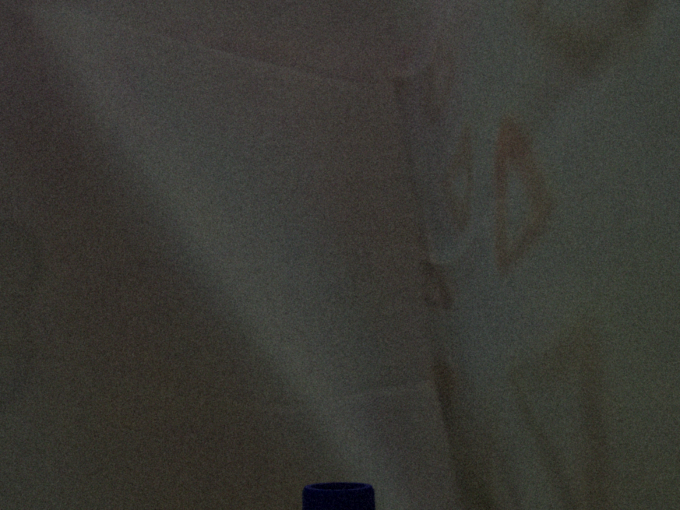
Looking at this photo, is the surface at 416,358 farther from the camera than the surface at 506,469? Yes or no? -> Yes
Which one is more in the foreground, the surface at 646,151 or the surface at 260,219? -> surface at 646,151
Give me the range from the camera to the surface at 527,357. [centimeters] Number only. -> 24.3
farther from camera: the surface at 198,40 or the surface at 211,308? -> surface at 198,40
